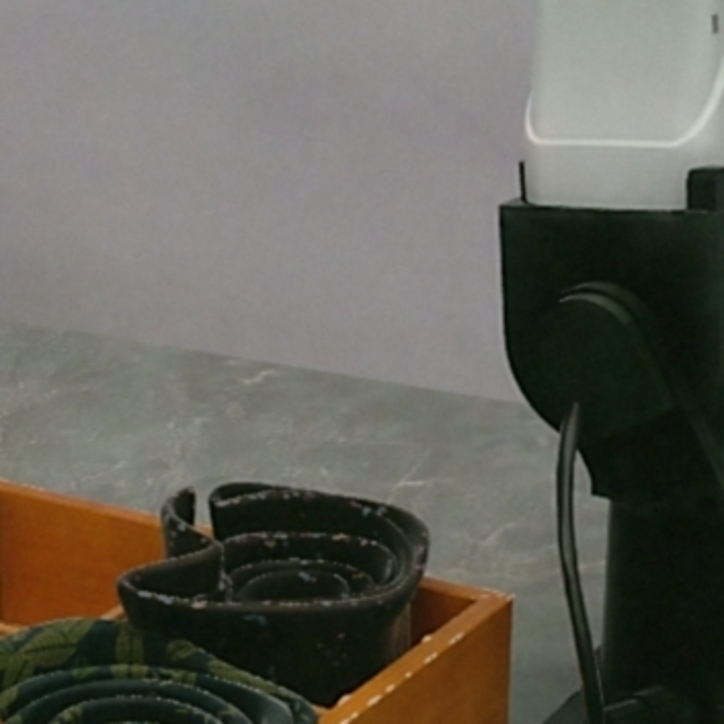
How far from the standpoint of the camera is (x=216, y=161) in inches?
44.62

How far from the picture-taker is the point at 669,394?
64.1cm

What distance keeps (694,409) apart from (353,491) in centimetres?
28.0

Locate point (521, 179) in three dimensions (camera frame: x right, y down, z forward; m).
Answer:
(0.043, -0.049, 0.667)

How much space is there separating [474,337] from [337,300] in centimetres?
6.8

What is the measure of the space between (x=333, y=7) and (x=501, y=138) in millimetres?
96

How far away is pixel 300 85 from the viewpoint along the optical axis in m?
1.10

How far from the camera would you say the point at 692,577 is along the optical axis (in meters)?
0.66

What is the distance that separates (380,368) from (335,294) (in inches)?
1.55

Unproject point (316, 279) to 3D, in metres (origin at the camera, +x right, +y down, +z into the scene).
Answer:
(-0.021, -0.038, 1.128)

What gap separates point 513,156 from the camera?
42.09 inches

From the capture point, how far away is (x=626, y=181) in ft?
2.12

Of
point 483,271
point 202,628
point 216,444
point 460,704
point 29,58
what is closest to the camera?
point 202,628

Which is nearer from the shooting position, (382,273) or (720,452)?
(720,452)

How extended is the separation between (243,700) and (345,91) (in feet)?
1.75

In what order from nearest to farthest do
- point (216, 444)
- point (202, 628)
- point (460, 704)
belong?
point (202, 628), point (460, 704), point (216, 444)

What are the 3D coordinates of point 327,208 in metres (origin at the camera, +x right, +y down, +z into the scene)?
(-0.016, -0.070, 1.116)

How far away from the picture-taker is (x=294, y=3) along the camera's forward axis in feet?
3.59

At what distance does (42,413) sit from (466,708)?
36.4cm

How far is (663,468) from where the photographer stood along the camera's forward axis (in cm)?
64.8

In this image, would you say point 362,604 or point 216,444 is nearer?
point 362,604

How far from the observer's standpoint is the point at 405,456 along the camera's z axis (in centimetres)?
94.5
